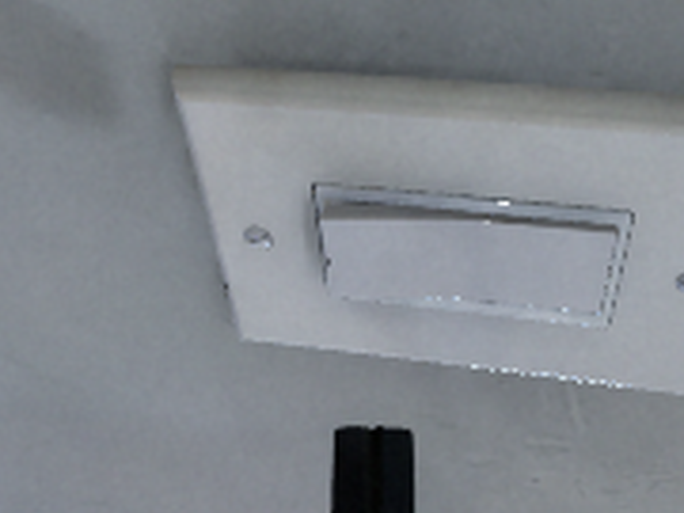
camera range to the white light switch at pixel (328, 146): 7 inches
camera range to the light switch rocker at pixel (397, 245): 7 inches
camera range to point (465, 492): 10 inches
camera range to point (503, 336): 8 inches
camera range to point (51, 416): 11 inches
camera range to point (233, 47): 7 inches
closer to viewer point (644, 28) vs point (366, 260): point (644, 28)
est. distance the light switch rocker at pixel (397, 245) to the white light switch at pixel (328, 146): 1 inch
